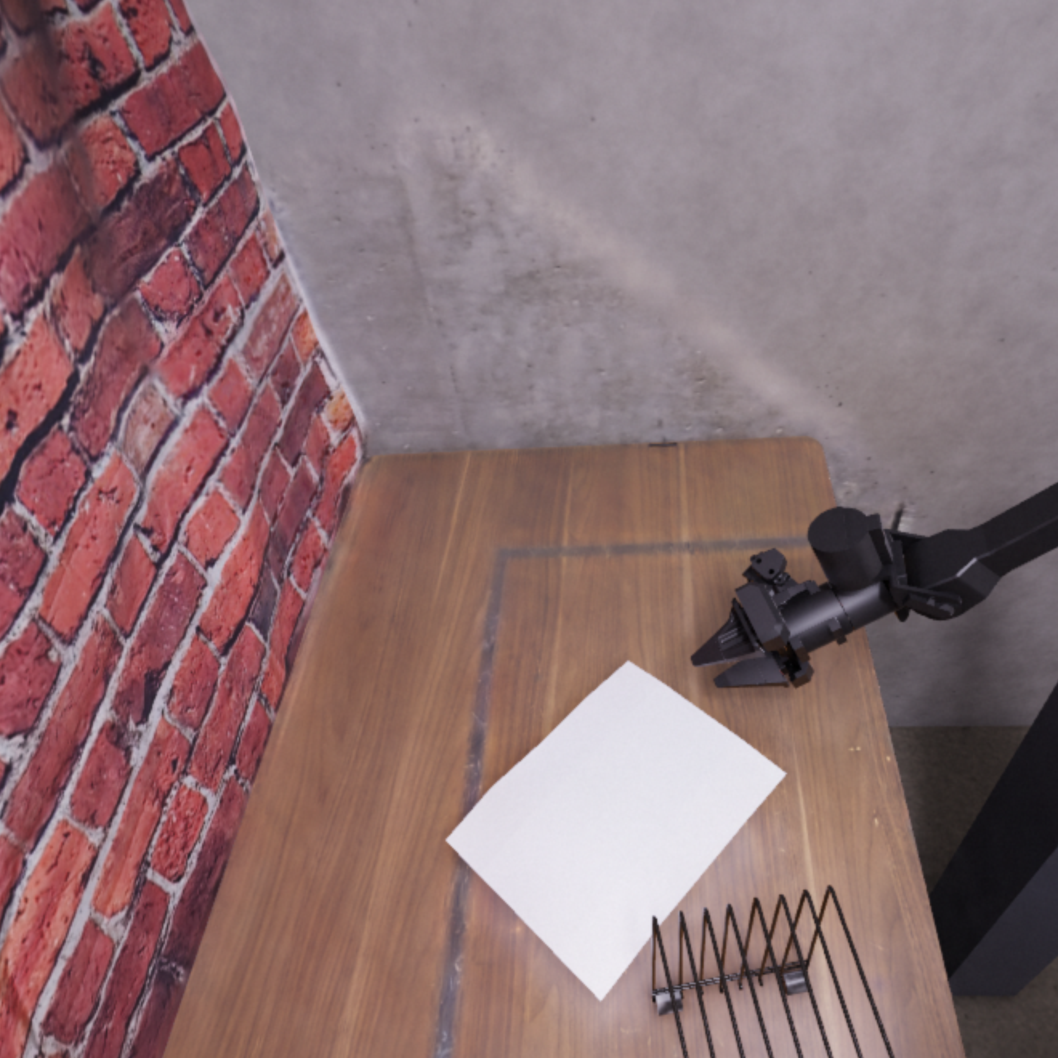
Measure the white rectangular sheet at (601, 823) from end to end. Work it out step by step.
Actual span ≈ 27.5 cm
Endpoints: (523, 920), (697, 707)
Span in pixels = sqrt((697 - 523)^2 + (920 - 707)^2) = 275 px
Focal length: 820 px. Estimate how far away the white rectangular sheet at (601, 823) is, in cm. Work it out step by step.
Distance = focal length * actual span / span in pixels = 820 * 27.5 / 275 = 82.0 cm
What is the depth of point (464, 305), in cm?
114.8
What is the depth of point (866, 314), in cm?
113.3
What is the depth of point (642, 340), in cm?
117.7
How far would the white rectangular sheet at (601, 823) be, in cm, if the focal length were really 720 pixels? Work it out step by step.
Distance = focal length * actual span / span in pixels = 720 * 27.5 / 275 = 72.0 cm
